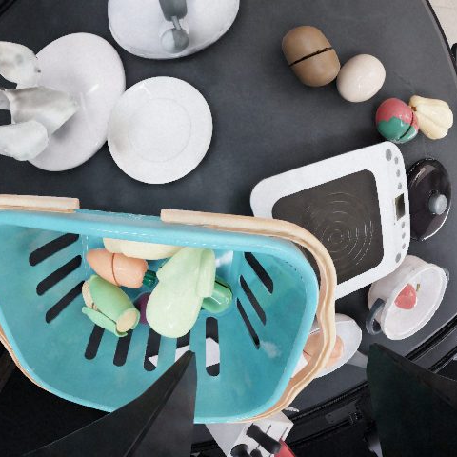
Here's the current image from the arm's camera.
1. Per the end effector's camera, does it need to go up or down to point at the teal basket @ (36,219)?
up
2. What translation of the gripper, in its own frame, lands the fingertips on the white utensil @ (21,72)?
16.7cm to the left; 15.1cm up; 1.5cm forward
3. Is the teal basket @ (36,219) located on the left relative to the gripper in this image? Answer yes or no.
yes
4. Need the vertical delta between the gripper's pointing axis and the white plate @ (169,146) in gripper coordinates.
12.6cm up
5. Checking alignment with the white plate @ (169,146): does the arm go left or right?
left
